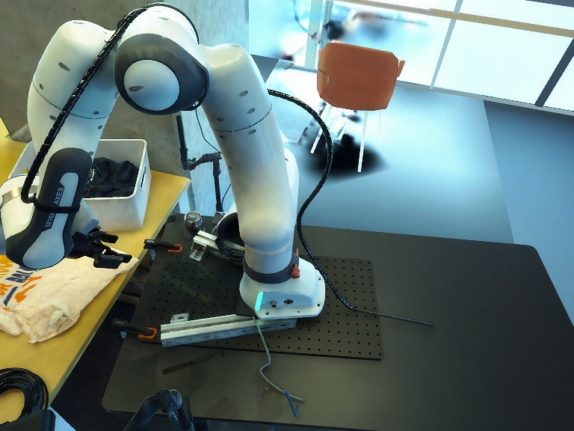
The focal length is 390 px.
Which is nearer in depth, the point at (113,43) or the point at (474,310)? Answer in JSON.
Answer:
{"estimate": "point at (113,43)"}
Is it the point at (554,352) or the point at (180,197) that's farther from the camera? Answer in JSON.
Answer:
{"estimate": "point at (180,197)"}
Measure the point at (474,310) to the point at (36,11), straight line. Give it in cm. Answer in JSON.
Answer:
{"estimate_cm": 152.0}
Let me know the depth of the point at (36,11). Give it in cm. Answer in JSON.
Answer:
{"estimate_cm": 113.6}
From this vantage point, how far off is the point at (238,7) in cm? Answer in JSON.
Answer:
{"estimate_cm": 161.9}
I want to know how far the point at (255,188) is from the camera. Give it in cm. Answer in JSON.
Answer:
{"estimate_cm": 68.1}
